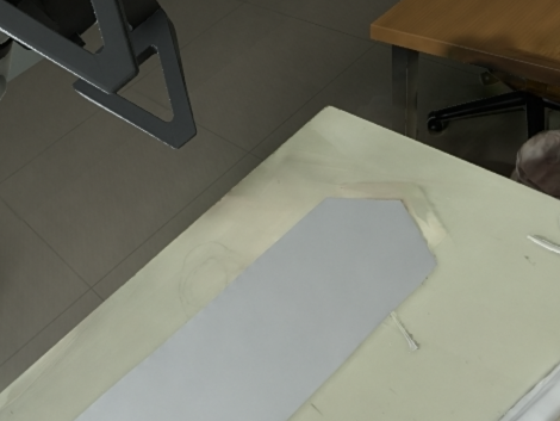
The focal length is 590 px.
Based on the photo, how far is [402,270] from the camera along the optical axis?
2.143 feet

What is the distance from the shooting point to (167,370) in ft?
1.987

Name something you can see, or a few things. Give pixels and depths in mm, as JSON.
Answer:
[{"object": "narrow white fabric strip", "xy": [554, 397], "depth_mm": 556}, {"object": "wide light grey strip", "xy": [181, 396], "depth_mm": 586}]

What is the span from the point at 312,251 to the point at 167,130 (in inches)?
15.54

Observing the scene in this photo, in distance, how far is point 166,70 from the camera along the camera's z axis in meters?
0.314

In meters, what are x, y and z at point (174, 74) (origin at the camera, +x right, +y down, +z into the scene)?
(-0.058, -0.074, 0.313)

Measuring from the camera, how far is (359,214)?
2.321 feet

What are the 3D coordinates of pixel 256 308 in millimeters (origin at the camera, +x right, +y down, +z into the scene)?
(-29, 103, 642)

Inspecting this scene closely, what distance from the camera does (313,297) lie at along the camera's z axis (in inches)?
25.31

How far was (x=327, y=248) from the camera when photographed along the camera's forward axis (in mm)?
681

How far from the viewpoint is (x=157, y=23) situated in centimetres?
32.0

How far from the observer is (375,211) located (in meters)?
0.707
